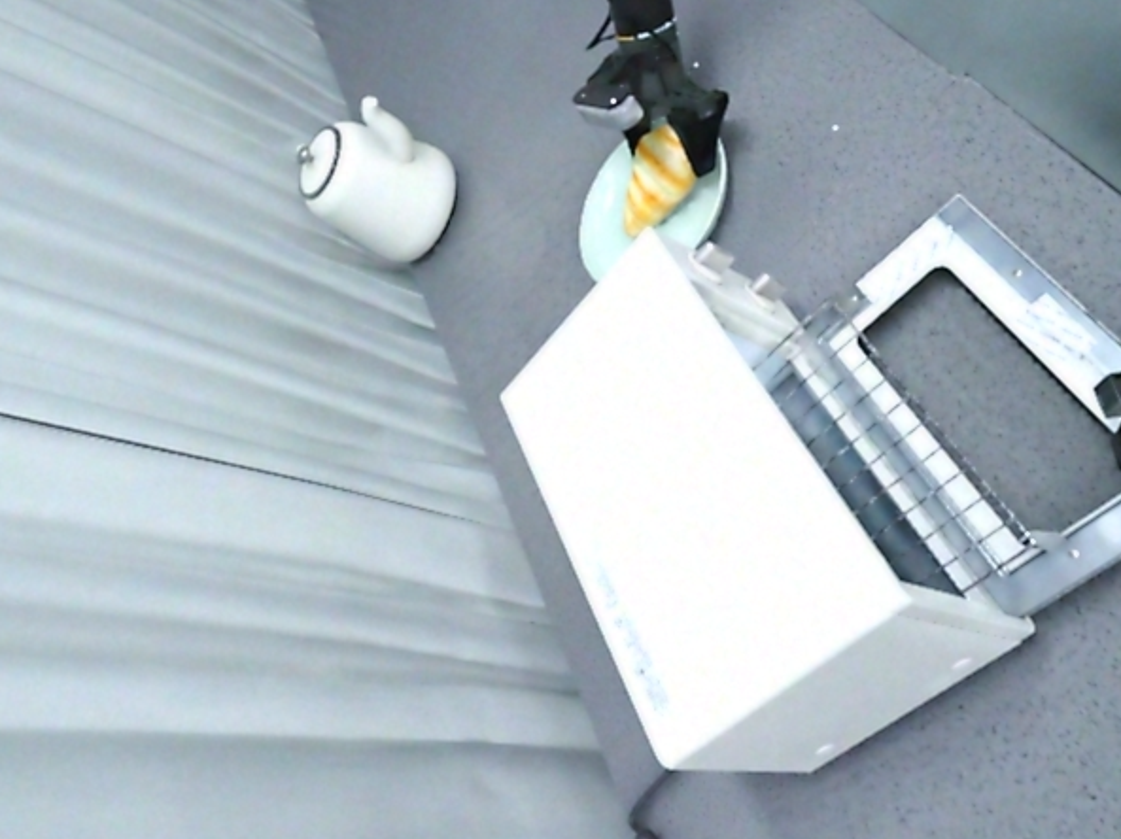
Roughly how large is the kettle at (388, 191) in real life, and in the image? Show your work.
Real size ~ 21.9 cm
Endpoints: (317, 134), (442, 234)
Apparent size = sqrt((442 - 317)**2 + (234 - 134)**2) = 160 px
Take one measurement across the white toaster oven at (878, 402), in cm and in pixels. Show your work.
Real size ~ 39.5 cm
Endpoints: (591, 604), (1054, 280)
Apparent size = sqrt((1054 - 591)**2 + (604 - 280)**2) = 565 px
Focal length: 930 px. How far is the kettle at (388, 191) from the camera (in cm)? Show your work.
Depth = focal length * real size / apparent size = 930 * 21.9 / 160 = 127.3 cm
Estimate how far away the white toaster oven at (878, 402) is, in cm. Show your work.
Depth = focal length * real size / apparent size = 930 * 39.5 / 565 = 65.0 cm
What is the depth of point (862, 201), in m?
0.817
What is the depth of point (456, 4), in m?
1.461
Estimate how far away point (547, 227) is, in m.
1.162
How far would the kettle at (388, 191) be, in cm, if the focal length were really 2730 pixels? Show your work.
Depth = focal length * real size / apparent size = 2730 * 21.9 / 160 = 373.7 cm
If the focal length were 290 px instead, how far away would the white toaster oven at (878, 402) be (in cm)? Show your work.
Depth = focal length * real size / apparent size = 290 * 39.5 / 565 = 20.3 cm
